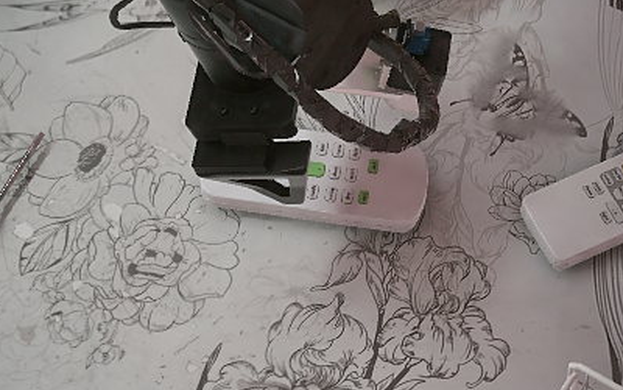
Q: Which is the more distant of pixel x=363, y=46 and pixel x=491, y=21?
A. pixel x=491, y=21
B. pixel x=363, y=46
A: A.
Q: In this picture, how far from the camera is the white remote control located at x=606, y=191?
A. 3.40 metres
B. 0.76 metres
C. 1.25 metres
D. 2.06 metres
A: C.
Q: What's the depth to pixel x=383, y=145?
A. 0.35 metres
B. 0.98 metres
C. 0.59 metres
D. 0.21 metres
A: B.
